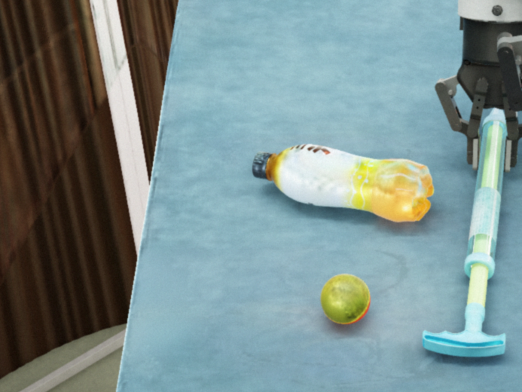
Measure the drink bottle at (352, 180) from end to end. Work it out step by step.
Physical size ≈ 18.9 cm
Opposite edges: (266, 163), (430, 196)
Size in the image = √((430 − 266)² + (196 − 163)²) = 167 px
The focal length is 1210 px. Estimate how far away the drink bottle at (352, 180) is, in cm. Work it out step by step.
Distance = focal length × physical size ÷ size in the image = 1210 × 18.9 ÷ 167 = 136.9 cm
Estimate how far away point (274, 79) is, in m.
1.60
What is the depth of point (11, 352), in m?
2.21
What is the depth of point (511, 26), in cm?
129.6
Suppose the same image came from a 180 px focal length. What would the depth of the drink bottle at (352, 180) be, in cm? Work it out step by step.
Distance = focal length × physical size ÷ size in the image = 180 × 18.9 ÷ 167 = 20.4 cm
